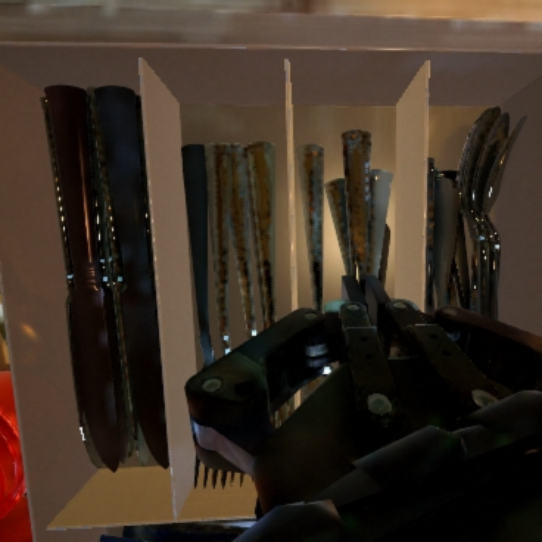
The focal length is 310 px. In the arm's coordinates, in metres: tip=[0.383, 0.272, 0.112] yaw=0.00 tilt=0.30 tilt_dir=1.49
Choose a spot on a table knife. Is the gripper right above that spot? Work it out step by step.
Table knife: pixel (68, 261)
Where the gripper would land: (350, 286)
Offset right in the picture: about -0.168 m
Offset up in the picture: about 0.020 m
Picture right, in the arm's axes = (cos(yaw), sin(yaw)) = (cos(0.00), sin(0.00)) = (1.000, 0.000)
Picture up, in the arm's axes = (-sin(yaw), cos(yaw)) = (0.000, 1.000)
Move = offset right * picture right + offset up * picture up = -0.168 * (1.000, 0.000) + 0.020 * (0.000, 1.000) = (-0.168, 0.020) m
Target = tip + move = (0.383, 0.272) + (-0.168, 0.020) = (0.215, 0.292) m
Length of the move = sqrt((-0.168)^2 + 0.020^2) = 0.169 m
Lined up (within 0.02 m)? 0.169 >= 0.02, so no
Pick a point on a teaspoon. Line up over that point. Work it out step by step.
Teaspoon: pixel (488, 152)
Where the gripper would land: (350, 286)
Offset right in the picture: about 0.086 m
Offset up in the picture: about 0.082 m
Picture right, in the arm's axes = (cos(yaw), sin(yaw)) = (cos(0.00), sin(0.00)) = (1.000, 0.000)
Picture up, in the arm's axes = (-sin(yaw), cos(yaw)) = (0.000, 1.000)
Move = offset right * picture right + offset up * picture up = 0.086 * (1.000, 0.000) + 0.082 * (0.000, 1.000) = (0.086, 0.082) m
Target = tip + move = (0.383, 0.272) + (0.086, 0.082) = (0.469, 0.354) m
Length of the move = sqrt(0.086^2 + 0.082^2) = 0.119 m
Lined up before the move (within 0.02 m)? 0.119 >= 0.02, so no
